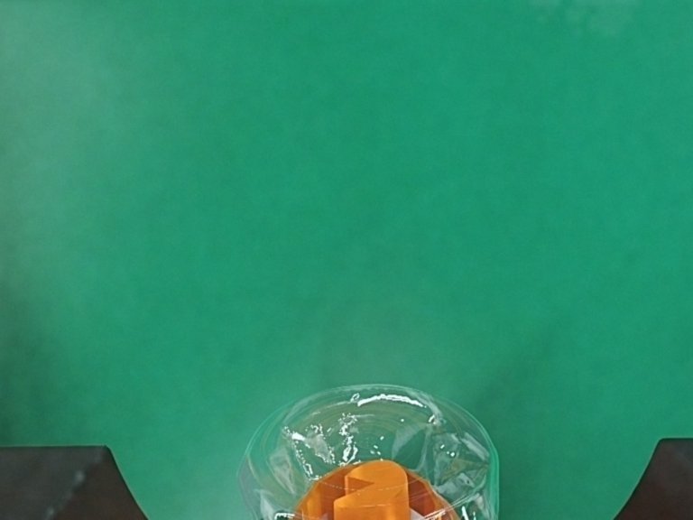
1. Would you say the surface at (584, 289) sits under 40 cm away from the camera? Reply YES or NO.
YES
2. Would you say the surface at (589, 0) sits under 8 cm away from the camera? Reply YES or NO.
NO
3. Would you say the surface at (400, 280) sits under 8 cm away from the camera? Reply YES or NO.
NO
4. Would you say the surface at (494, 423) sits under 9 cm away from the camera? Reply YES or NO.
NO
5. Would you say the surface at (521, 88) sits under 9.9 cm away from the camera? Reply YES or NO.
NO
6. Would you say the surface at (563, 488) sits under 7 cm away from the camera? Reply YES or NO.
NO
